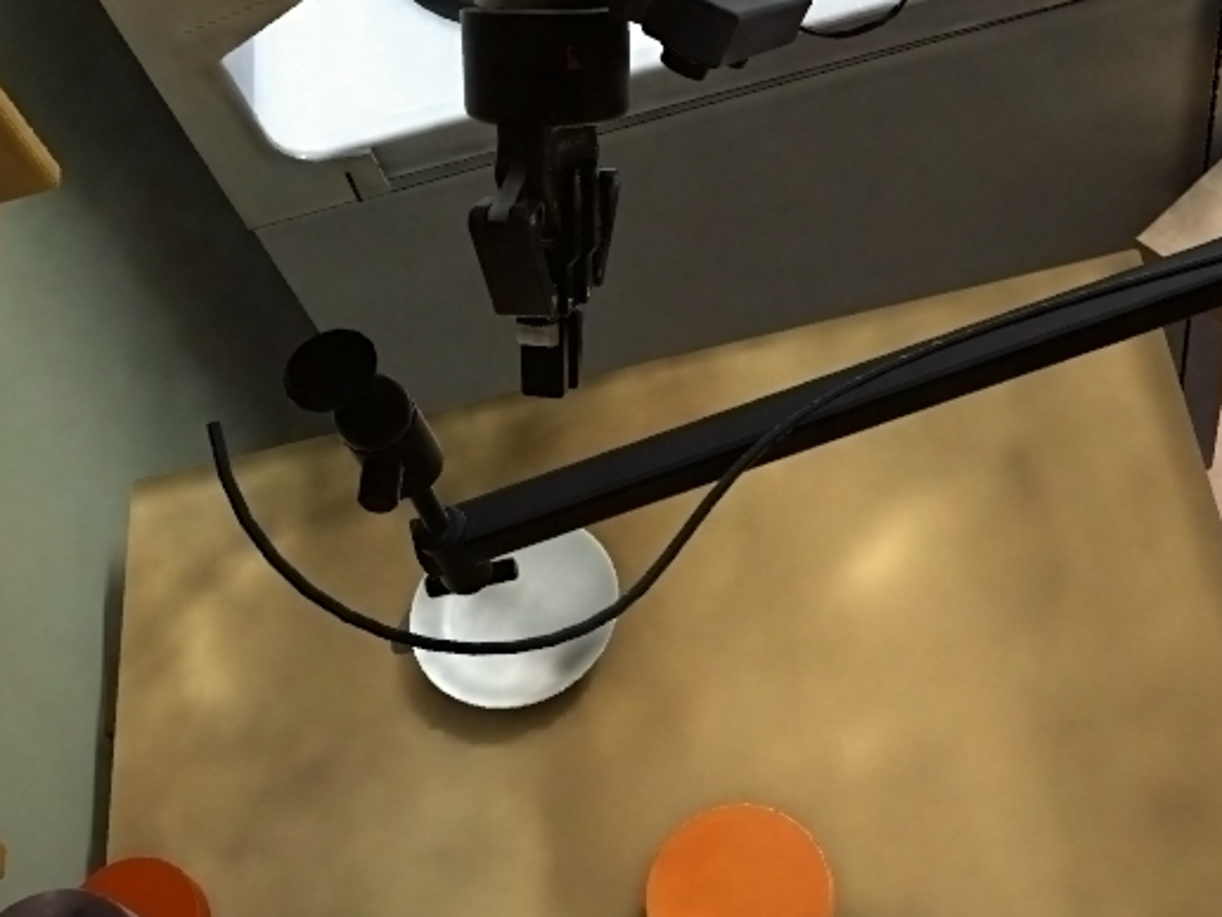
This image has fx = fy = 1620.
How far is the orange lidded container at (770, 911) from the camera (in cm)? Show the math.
Real size ~ 7.8 cm
Opposite edges: (644, 898), (833, 898)
Size in pixels = 833 - 644 = 189 px
Depth = focal length * real size / size in pixels = 1620 * 7.8 / 189 = 66.9 cm
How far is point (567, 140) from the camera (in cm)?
72.5
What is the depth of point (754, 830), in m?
0.67
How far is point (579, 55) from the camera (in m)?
0.69
